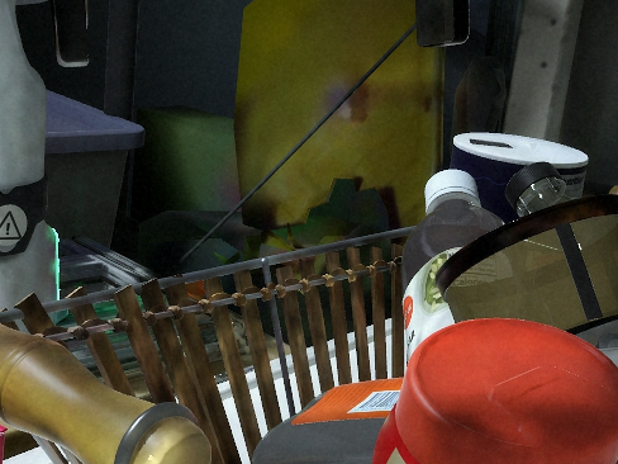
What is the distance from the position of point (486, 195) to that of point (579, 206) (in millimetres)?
221

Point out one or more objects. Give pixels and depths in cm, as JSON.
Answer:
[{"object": "storage box", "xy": [72, 118], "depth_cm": 136.7}]

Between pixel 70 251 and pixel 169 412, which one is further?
pixel 70 251

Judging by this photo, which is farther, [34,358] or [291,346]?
[291,346]

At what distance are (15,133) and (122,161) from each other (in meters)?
0.417

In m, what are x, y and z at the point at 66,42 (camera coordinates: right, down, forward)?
(-0.054, -0.042, 0.239)

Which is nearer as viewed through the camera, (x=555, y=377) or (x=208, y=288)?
(x=555, y=377)

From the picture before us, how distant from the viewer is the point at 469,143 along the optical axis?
649mm

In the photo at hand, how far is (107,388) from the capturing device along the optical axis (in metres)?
0.241

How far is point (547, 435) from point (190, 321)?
223 mm

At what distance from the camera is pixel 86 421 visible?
0.232 meters

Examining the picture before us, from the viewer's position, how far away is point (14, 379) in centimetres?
24.5

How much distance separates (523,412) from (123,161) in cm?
104.5

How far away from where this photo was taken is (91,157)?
1243 millimetres

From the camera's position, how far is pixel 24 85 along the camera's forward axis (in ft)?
2.797

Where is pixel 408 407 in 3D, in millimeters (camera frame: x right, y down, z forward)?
(27, 48, 288)

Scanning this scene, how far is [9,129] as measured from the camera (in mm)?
853

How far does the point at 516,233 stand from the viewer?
0.408m
